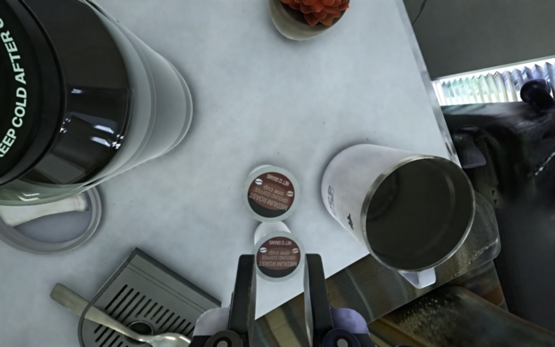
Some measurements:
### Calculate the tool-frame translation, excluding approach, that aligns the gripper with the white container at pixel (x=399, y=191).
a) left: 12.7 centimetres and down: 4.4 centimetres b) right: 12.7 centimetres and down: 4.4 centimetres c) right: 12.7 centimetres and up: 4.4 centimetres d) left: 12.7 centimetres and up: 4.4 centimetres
b) right: 12.7 centimetres and down: 4.4 centimetres

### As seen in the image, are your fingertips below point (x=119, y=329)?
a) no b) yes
a) no

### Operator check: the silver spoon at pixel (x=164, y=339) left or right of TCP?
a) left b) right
a) left

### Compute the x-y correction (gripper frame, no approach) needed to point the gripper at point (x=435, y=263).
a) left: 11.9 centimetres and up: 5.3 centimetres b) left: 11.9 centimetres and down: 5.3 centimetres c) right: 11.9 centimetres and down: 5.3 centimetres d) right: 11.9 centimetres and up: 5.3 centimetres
c) right: 11.9 centimetres and down: 5.3 centimetres

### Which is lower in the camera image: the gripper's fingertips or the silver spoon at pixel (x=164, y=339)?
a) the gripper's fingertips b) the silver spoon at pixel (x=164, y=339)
b) the silver spoon at pixel (x=164, y=339)

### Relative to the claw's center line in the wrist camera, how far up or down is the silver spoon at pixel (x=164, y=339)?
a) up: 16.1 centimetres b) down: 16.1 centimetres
b) down: 16.1 centimetres

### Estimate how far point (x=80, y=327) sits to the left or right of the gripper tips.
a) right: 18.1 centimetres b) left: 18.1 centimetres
b) left: 18.1 centimetres

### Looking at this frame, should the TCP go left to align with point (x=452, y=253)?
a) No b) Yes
a) No

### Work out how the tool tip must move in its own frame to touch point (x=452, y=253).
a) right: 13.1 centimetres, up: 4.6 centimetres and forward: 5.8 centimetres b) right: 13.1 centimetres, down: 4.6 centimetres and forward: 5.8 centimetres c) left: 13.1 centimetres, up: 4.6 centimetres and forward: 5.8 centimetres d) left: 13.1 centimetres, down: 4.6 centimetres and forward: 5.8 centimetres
b) right: 13.1 centimetres, down: 4.6 centimetres and forward: 5.8 centimetres

